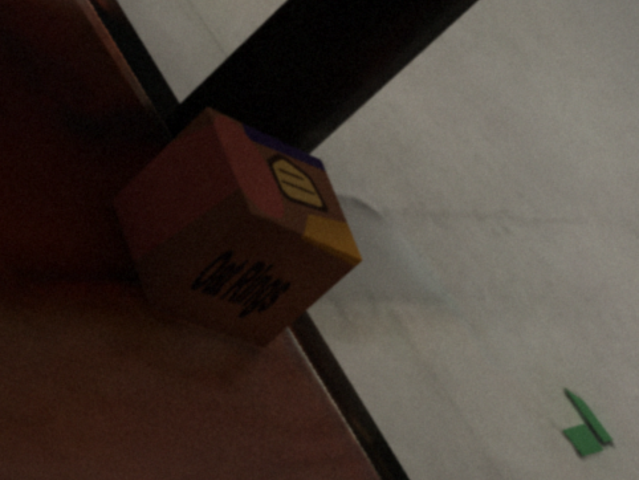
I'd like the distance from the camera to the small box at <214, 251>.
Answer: 82.3 centimeters.
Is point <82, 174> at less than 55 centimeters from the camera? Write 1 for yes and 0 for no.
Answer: 0
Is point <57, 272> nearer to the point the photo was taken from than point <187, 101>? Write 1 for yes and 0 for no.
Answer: 1
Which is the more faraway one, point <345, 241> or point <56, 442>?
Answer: Point <345, 241>.
